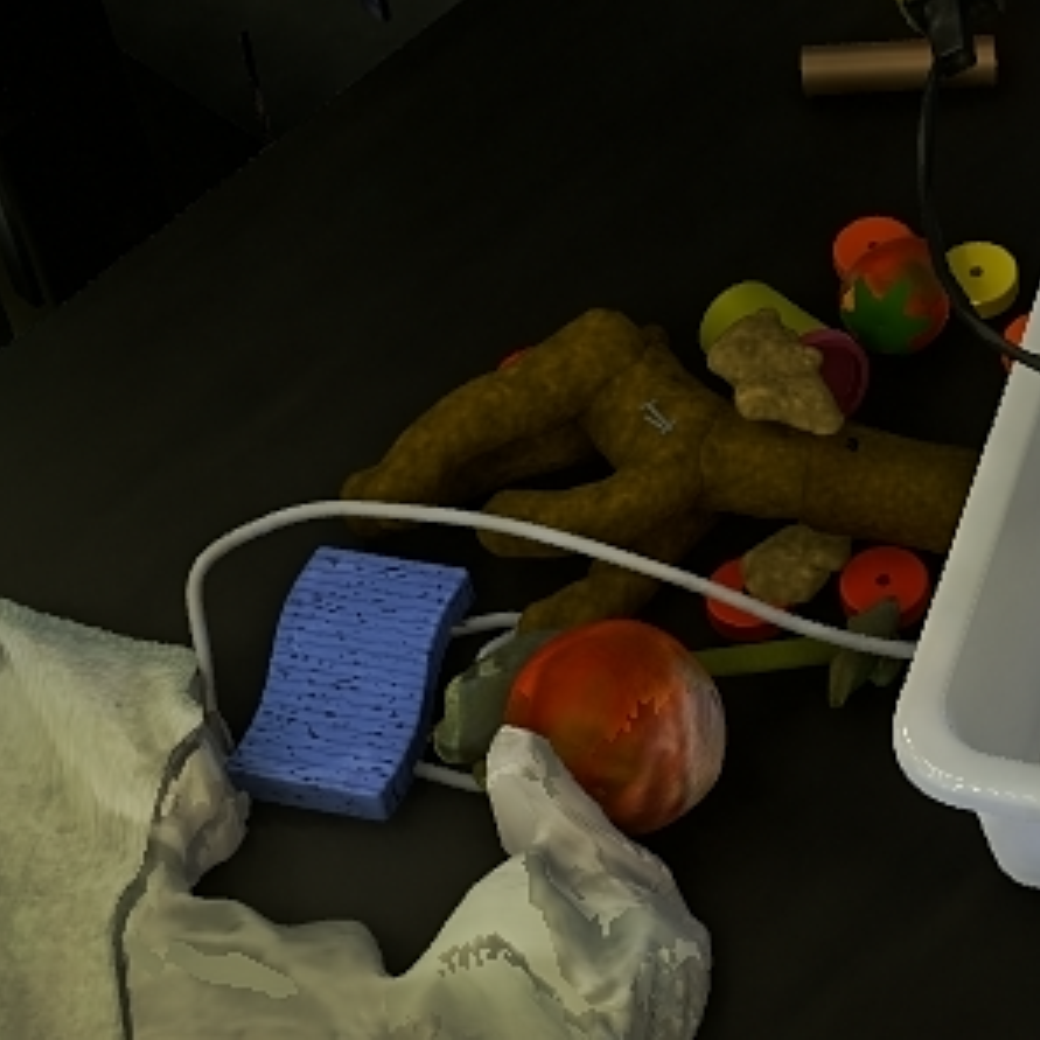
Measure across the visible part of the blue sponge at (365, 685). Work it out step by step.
True size: about 6.5 cm
Opposite edges: (273, 654), (433, 708)
Apparent size = sqrt((433 - 273)^2 + (708 - 654)^2) = 169 px
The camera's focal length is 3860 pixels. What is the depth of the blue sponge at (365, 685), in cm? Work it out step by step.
Depth = focal length * true size / apparent size = 3860 * 6.5 / 169 = 148.5 cm
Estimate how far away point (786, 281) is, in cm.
158.5
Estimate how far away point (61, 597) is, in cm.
149.8
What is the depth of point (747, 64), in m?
1.672
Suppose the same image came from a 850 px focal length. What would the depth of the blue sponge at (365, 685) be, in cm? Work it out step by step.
Depth = focal length * true size / apparent size = 850 * 6.5 / 169 = 32.7 cm
